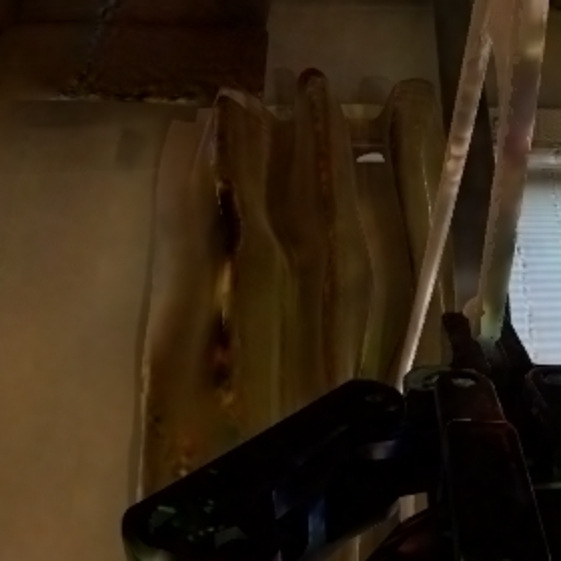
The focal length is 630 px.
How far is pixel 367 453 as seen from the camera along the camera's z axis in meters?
0.113

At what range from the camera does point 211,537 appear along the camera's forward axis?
0.266ft

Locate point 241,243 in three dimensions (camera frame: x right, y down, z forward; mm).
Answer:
(-63, -59, 1003)

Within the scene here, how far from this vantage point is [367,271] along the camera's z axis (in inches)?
40.85

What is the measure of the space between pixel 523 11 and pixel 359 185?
1.202 metres

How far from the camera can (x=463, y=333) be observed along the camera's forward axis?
0.146 m

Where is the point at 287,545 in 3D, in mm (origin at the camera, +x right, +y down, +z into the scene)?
(0, 47, 105)

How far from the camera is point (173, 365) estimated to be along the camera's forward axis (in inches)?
42.98

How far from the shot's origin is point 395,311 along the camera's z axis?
3.694ft

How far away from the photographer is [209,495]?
0.090 meters

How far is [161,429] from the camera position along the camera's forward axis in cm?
105.5

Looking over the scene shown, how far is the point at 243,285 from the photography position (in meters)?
0.973

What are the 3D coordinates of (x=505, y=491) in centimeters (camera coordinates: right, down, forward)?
(3.0, 3.0, 7.9)

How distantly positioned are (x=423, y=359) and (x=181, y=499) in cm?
88.9
